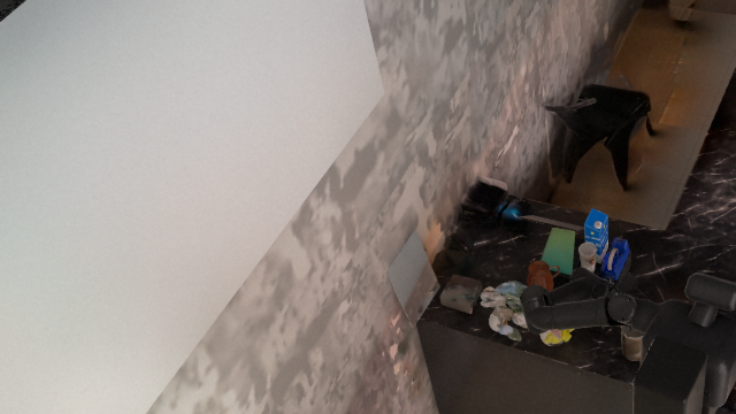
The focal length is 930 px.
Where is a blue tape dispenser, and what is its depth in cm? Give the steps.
Position in the image: (622, 251)
Endpoints: (606, 278), (623, 239)
Size in pixels = √((623 − 606)² + (278 − 239)²) = 43 px
True size ≈ 16.9 cm
Depth = focal length × true size / size in pixels = 930 × 16.9 / 43 = 365.5 cm
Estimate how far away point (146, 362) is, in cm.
233.1
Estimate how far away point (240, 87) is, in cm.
241.5
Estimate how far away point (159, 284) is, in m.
2.306
